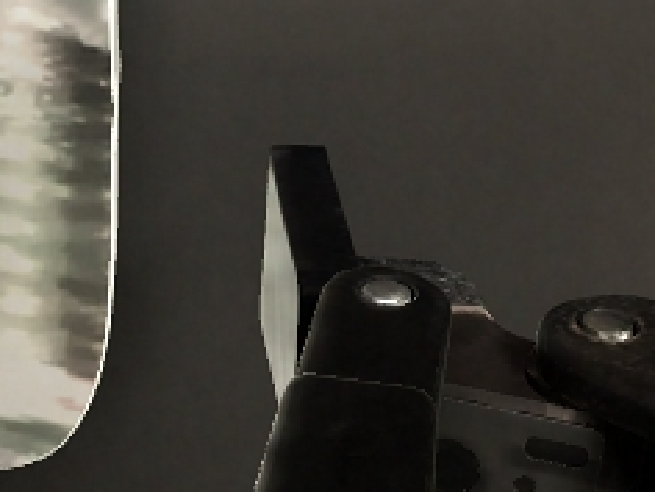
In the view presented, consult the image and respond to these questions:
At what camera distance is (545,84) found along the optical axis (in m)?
0.223

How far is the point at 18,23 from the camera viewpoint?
187mm

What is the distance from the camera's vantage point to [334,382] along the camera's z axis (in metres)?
0.104

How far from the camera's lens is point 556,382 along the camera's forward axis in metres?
0.121

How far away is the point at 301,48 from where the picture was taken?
8.47 inches

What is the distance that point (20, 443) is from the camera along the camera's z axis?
219 millimetres

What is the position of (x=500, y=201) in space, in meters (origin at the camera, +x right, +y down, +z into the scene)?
(0.029, -0.008, 0.232)

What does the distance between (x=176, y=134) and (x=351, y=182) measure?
0.030 metres

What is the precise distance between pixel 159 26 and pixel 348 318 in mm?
103

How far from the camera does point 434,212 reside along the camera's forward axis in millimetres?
231

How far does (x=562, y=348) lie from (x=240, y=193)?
0.368 ft

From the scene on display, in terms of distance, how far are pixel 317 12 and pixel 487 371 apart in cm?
10.1

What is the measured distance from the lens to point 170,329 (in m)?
0.236

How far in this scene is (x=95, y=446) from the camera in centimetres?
24.5

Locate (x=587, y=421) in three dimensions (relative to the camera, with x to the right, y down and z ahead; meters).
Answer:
(0.022, 0.015, 0.121)

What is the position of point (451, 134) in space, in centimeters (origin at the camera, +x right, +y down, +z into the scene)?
(2.0, -1.8, 22.5)
